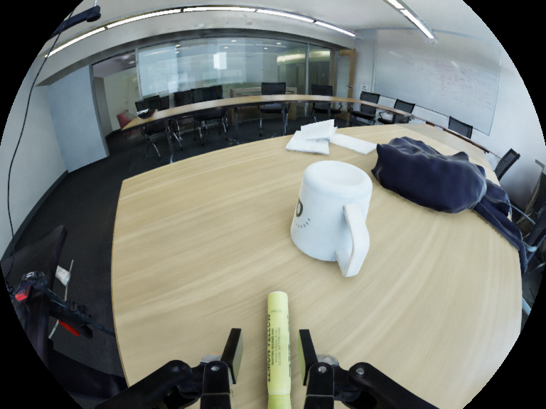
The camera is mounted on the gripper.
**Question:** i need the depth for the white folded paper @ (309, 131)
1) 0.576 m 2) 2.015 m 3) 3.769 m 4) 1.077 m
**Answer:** 1

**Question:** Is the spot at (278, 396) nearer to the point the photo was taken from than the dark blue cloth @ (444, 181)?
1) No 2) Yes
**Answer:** 2

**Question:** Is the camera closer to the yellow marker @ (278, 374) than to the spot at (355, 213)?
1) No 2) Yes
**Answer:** 2

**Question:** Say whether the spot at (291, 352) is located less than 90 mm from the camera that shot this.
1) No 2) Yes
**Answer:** 1

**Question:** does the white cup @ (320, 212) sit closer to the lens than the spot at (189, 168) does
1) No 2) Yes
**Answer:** 2

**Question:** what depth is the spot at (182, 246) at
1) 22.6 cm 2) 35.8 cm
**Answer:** 1

